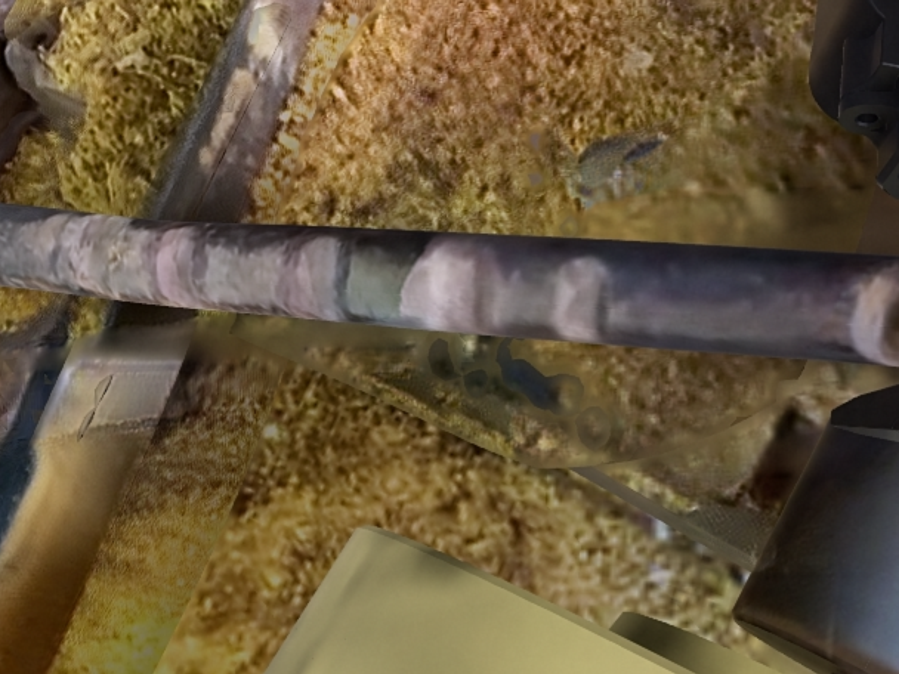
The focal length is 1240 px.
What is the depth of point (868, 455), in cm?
37.0
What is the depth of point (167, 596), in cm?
58.5
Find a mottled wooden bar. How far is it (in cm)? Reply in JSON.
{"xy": [221, 272], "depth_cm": 48.8}
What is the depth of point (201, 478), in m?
0.58
